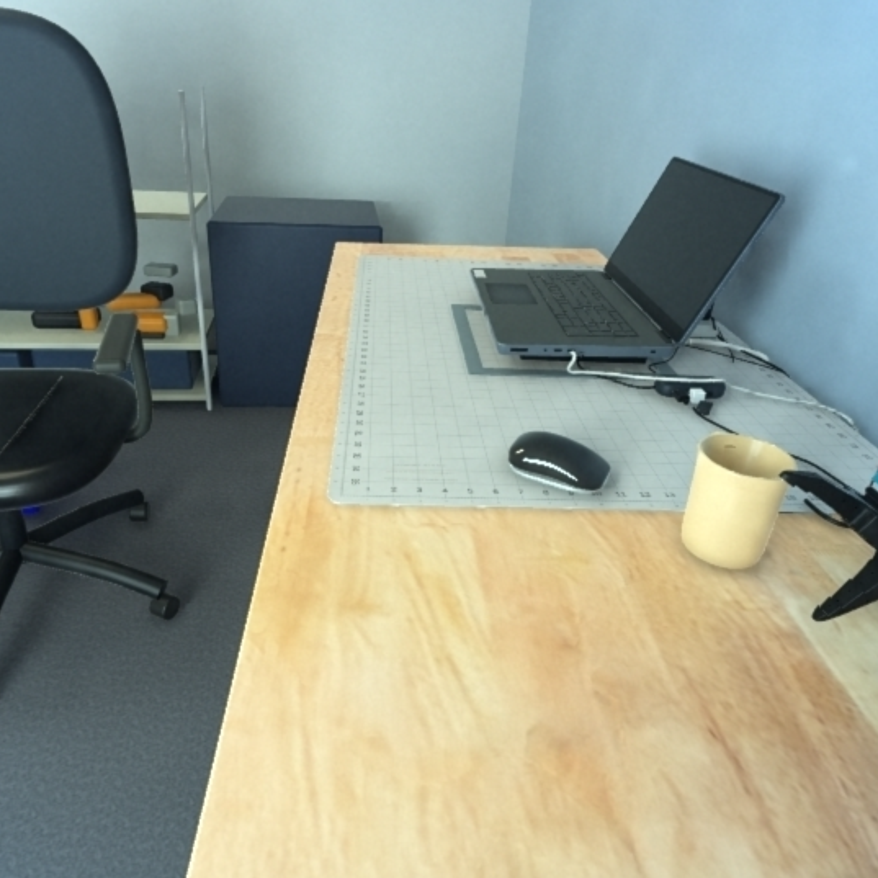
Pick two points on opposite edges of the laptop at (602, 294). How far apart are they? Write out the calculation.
Actual span ≈ 40.7 cm
Opposite edges: (498, 352), (784, 194)
Span in the image = √((784 − 498)² + (352 − 194)²) = 327 px
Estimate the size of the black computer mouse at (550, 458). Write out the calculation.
Actual span ≈ 10.2 cm
Opposite edges: (510, 446), (607, 475)
Span in the image = √((607 − 510)² + (475 − 446)²) = 101 px
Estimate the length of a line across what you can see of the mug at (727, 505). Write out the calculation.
Actual span ≈ 11.8 cm
Opposite edges: (705, 560), (755, 438)
Span in the image = √((755 − 705)² + (560 − 438)²) = 132 px
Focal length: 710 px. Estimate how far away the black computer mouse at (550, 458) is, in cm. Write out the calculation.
Distance from the camera = focal length × actual span / span in the image = 710 × 10.2 / 101 = 71.7 cm
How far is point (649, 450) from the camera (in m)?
0.798
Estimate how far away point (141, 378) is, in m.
1.367
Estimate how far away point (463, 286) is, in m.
1.333
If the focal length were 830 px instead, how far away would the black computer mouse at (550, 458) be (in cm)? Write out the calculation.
Distance from the camera = focal length × actual span / span in the image = 830 × 10.2 / 101 = 83.8 cm
